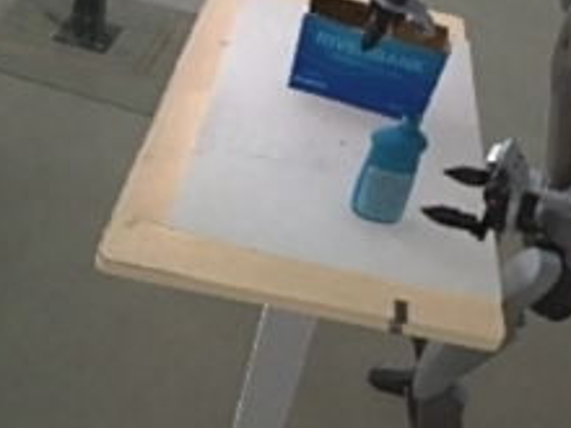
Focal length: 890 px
the spot at pixel (559, 84)-the spot at pixel (455, 395) closer to camera ... The spot at pixel (559, 84)
closer: the spot at pixel (559, 94) or the spot at pixel (367, 63) ... The spot at pixel (559, 94)
camera depth of the blue detergent bottle located at (388, 190) ... 1.34 m
distant one of the spot at pixel (367, 175), the spot at pixel (478, 232) ... The spot at pixel (367, 175)
the spot at pixel (515, 320) depth (from camera) ... 1.46 m
distance between the blue detergent bottle located at (388, 190) and the spot at pixel (559, 84) ... 0.30 m
